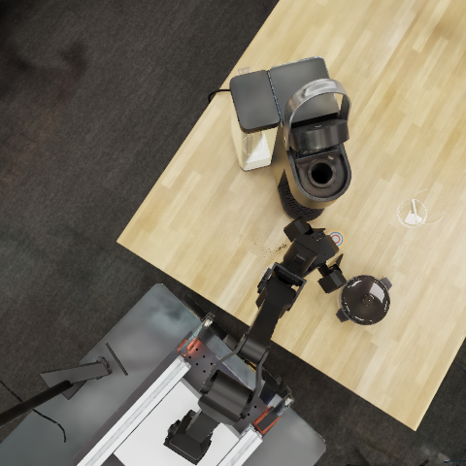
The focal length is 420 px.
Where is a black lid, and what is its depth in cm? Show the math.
Pixel: (356, 296)
Edge pixels: (365, 274), (365, 325)
Apparent size = 325 - 274 = 51 px
Physical size ≈ 12.2 cm
Depth = focal length × physical size / apparent size = 420 × 12.2 / 51 = 100.5 cm
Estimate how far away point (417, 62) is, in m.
1.185
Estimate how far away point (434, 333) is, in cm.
108.1
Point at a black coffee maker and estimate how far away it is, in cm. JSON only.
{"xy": [309, 147], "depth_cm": 76.4}
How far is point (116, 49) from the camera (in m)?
1.922
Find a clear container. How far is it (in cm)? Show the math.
Pixel: (432, 212)
Edge pixels: (397, 215), (444, 202)
Apparent size = √((444 - 397)² + (215 - 202)²) = 49 px
Physical size ≈ 12.2 cm
Depth = focal length × physical size / apparent size = 420 × 12.2 / 49 = 104.6 cm
